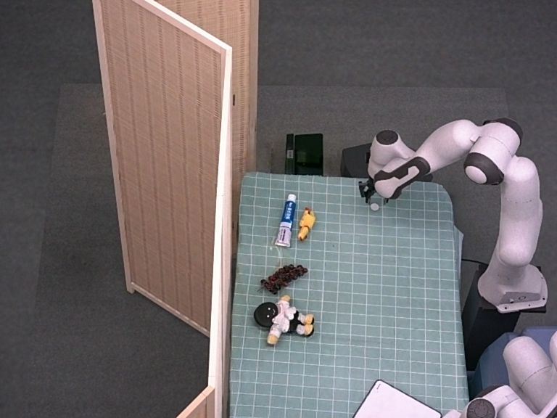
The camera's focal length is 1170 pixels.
The z-distance from the camera to the spot at <235, 107> is 3.92 meters.
From where the picture was taken, the yellow rubber chicken @ <307, 225> is about 3.89 meters away.
The distance between the lens and the spot at <447, 290> is 3.80 meters.
Of the two, the spot at <190, 261> and the spot at <207, 403>, the one nearest the camera is the spot at <207, 403>.
